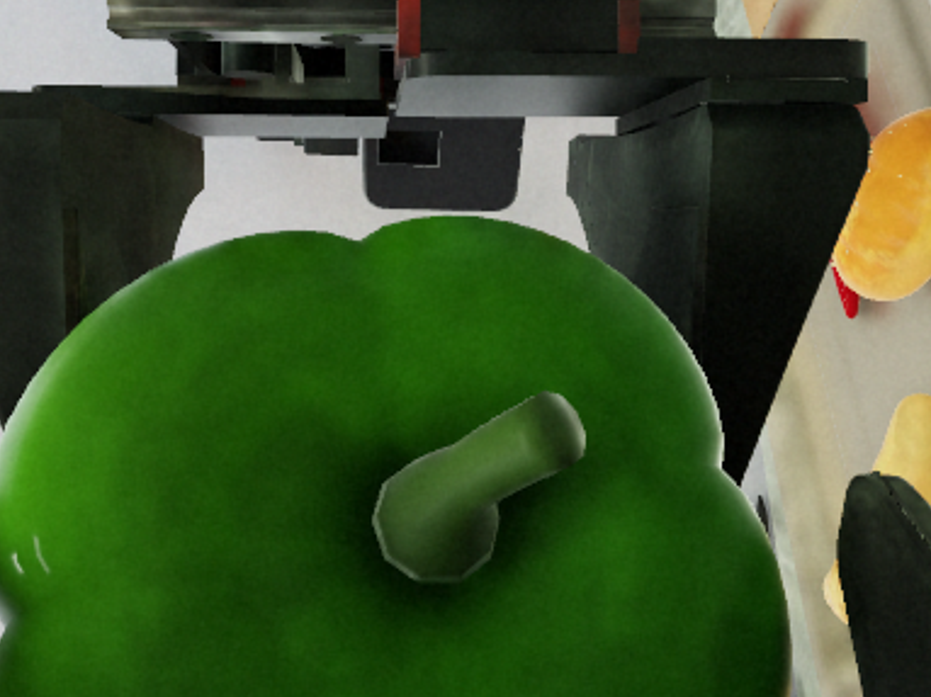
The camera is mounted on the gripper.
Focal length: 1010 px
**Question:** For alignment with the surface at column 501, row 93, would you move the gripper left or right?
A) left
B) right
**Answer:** B

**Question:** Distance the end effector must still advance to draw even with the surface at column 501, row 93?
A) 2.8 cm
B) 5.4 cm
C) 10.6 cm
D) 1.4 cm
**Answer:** B

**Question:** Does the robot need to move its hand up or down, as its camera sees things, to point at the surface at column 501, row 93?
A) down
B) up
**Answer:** B

